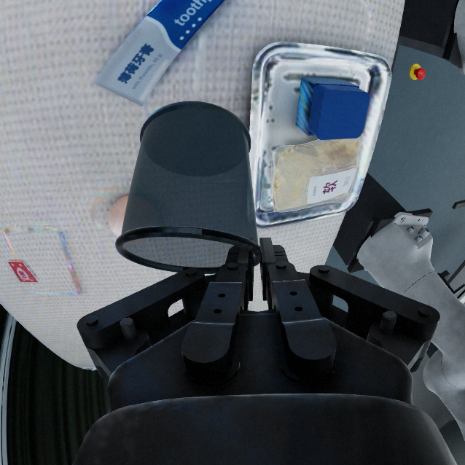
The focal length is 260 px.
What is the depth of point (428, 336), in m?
0.067
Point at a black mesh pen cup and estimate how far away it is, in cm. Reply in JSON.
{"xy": [175, 220], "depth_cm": 11.6}
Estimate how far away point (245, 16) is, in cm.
21.3
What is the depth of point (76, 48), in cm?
17.8
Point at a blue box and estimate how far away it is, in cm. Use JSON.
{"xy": [340, 110], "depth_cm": 25.2}
